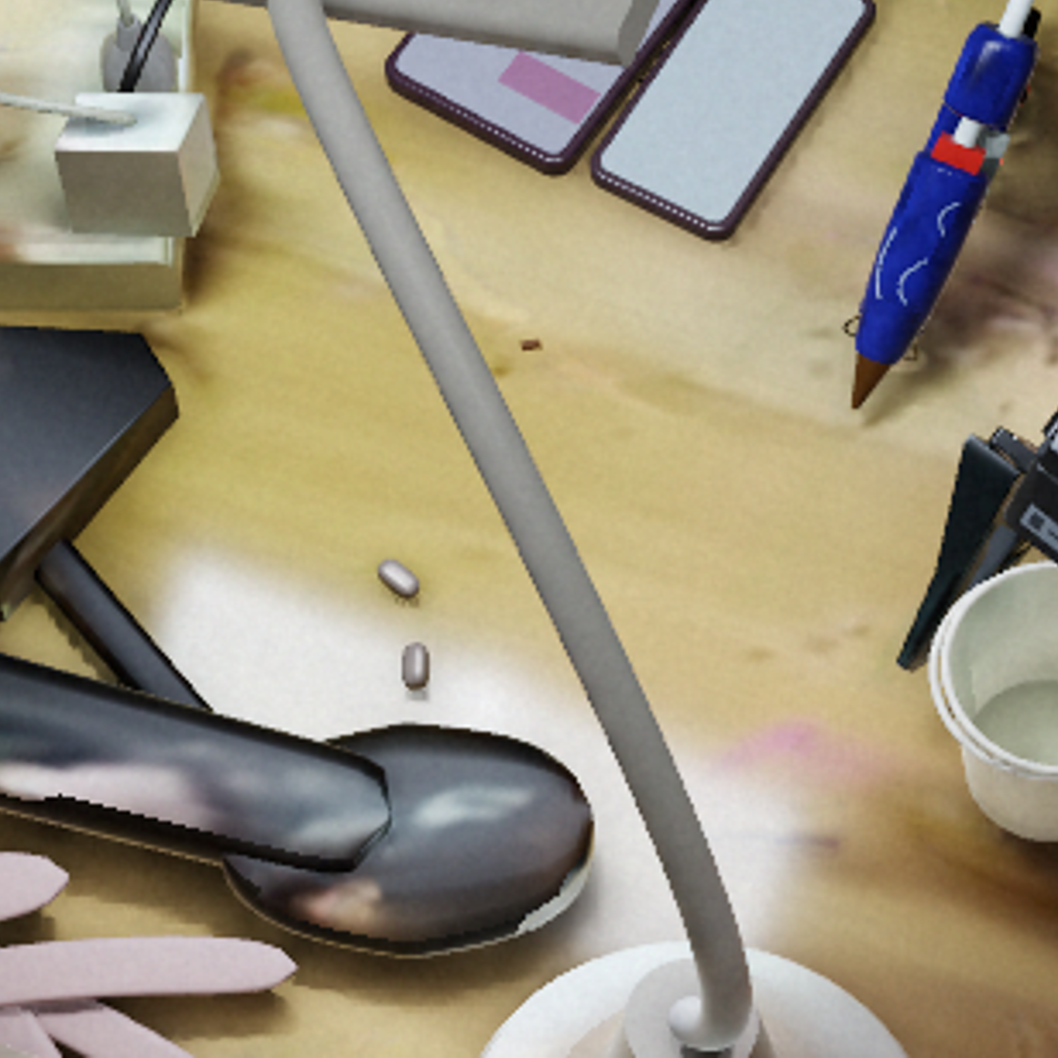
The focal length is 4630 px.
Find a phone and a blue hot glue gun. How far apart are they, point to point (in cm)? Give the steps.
Phone: pixel (664, 149), depth ~ 162.8 cm
Blue hot glue gun: pixel (915, 231), depth ~ 153.8 cm
Offset across the image ~ 7.7 cm
Depth offset = 162.8 - 153.8 = 9.0 cm
Total distance = sqrt(offset across the image**2 + depth offset**2) = sqrt(7.7**2 + 9.0**2) = 11.8 cm
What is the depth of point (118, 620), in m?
1.562
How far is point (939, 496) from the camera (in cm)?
156.0
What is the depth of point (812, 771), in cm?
151.6
